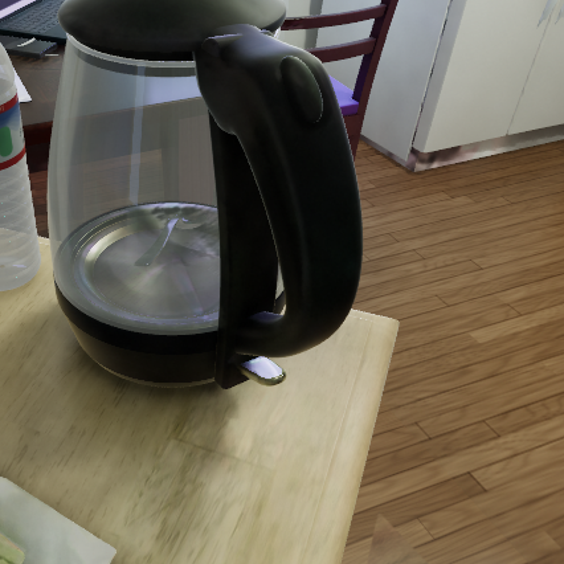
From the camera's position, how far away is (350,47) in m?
1.960

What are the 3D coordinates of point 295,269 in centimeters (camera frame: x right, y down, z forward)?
(0.4, -0.4, 29.7)

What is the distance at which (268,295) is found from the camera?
0.370m

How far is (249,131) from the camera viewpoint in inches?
11.26

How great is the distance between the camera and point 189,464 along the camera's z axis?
366 millimetres

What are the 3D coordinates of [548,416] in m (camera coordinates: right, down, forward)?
(0.642, 0.349, 1.777)

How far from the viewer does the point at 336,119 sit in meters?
0.298

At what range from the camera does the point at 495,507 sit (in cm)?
151.5

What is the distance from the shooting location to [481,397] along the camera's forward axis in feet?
5.898

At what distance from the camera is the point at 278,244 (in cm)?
29.9

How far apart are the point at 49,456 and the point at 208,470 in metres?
0.094
